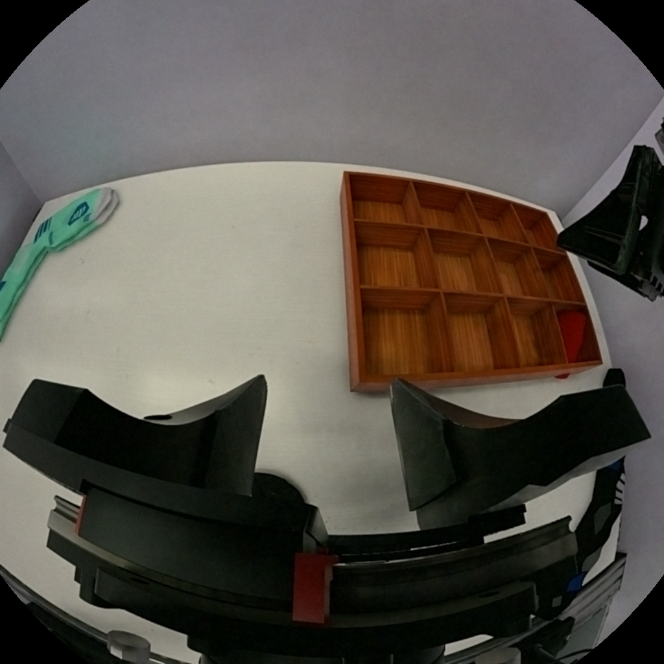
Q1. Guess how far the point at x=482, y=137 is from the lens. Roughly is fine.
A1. 33 centimeters.

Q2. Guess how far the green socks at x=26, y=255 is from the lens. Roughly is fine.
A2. 28 centimeters.

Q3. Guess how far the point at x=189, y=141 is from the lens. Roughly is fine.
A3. 34 centimeters.

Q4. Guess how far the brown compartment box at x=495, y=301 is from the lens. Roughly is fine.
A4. 28 centimeters.

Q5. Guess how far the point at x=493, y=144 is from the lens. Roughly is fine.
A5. 34 centimeters.

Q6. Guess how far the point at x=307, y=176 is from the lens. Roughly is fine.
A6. 38 centimeters.

